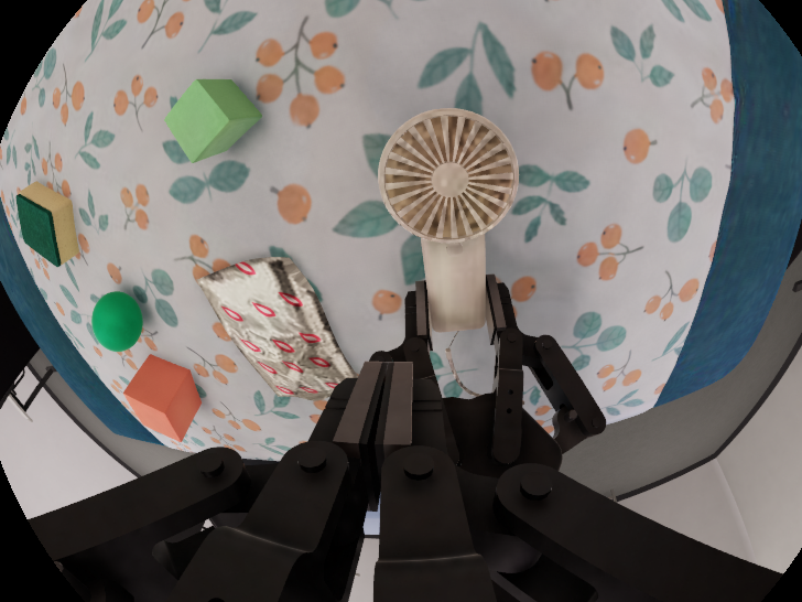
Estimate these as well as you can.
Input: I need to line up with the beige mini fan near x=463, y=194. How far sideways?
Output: Right: 28 millimeters.
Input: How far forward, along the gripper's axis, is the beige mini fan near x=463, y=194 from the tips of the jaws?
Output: 69 millimeters.
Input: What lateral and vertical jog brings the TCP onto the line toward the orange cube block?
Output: Left: 264 millimeters and down: 127 millimeters.
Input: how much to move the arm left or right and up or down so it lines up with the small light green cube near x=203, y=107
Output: Left: 108 millimeters and up: 118 millimeters.
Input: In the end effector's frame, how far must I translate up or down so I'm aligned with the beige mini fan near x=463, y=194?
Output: Up: 59 millimeters.
